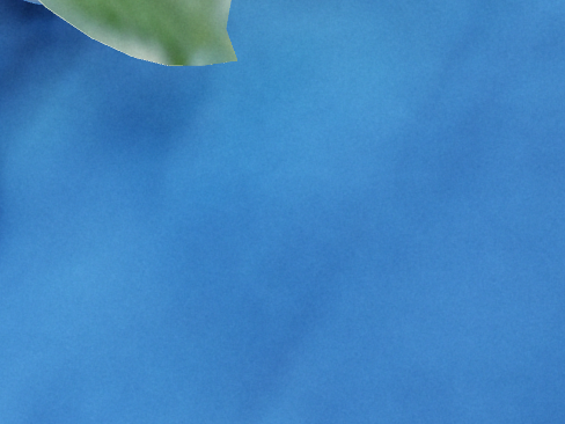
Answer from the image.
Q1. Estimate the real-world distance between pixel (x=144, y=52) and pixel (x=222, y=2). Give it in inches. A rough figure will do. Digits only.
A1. 1

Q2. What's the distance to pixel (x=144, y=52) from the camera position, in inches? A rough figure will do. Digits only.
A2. 8

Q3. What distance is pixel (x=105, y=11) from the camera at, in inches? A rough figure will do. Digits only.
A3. 8

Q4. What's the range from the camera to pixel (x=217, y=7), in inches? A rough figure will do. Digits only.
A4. 9

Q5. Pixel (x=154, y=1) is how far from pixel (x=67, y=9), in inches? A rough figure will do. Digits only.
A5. 1

